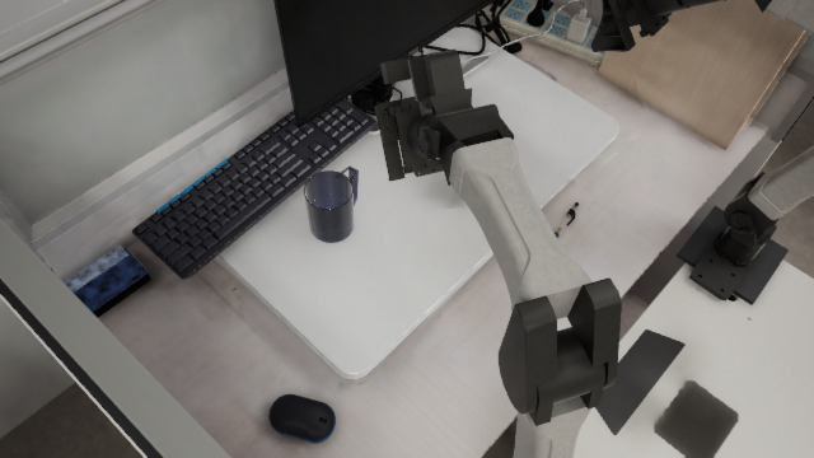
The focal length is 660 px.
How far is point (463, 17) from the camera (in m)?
1.249
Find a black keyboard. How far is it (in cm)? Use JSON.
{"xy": [193, 238], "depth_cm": 103.9}
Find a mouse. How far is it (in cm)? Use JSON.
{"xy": [300, 416], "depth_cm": 92.2}
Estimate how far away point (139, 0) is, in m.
0.840
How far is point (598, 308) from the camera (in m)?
0.555
